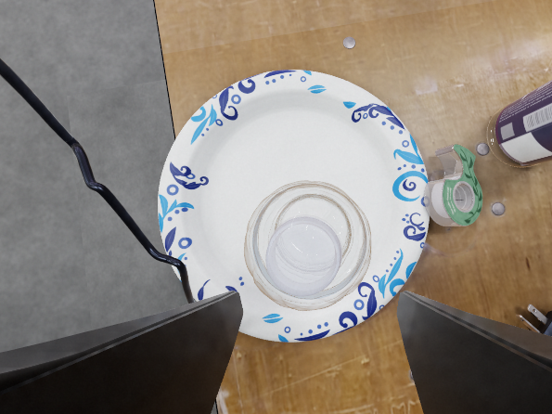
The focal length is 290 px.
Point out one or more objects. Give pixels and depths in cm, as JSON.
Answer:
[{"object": "green tape dispenser", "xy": [447, 203], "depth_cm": 22.3}]

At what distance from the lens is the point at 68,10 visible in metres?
1.200

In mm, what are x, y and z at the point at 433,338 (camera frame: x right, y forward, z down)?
(39, 64, 31)

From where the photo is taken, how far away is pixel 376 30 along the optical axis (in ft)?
0.906

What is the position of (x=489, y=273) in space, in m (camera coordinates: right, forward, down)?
(0.217, 0.251, 0.066)

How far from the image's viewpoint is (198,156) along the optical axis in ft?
0.959

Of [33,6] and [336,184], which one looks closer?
[336,184]

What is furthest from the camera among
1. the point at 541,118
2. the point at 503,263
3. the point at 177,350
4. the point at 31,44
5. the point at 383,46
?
the point at 31,44

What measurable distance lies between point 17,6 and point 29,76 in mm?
280

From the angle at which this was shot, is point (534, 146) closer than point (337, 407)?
Yes

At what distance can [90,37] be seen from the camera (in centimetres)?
118.2

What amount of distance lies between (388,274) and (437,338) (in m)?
0.205

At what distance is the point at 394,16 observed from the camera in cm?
27.3

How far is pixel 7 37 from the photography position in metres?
1.236

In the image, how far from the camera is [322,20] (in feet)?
0.941

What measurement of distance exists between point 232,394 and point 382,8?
1.369 ft

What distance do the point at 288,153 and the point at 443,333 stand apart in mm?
245

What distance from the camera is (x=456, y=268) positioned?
0.843ft
